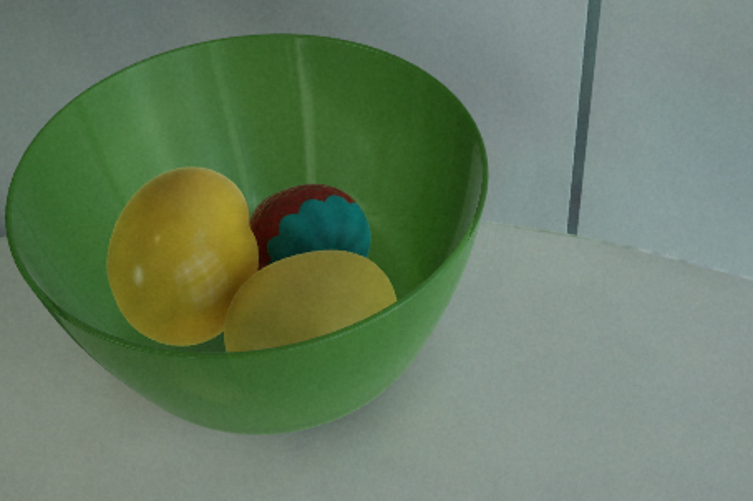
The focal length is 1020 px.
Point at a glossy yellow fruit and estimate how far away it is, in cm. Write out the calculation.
Location: (168, 301)
Edge pixels: (139, 331), (225, 175)
Size in pixels = √((225 − 139)² + (331 − 175)²) = 178 px
Actual size ≈ 6.1 cm
Distance = focal length × actual size ÷ size in pixels = 1020 × 6.1 ÷ 178 = 35.0 cm
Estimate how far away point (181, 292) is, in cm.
33.4
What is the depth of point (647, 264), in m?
0.405
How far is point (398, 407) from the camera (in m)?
0.361
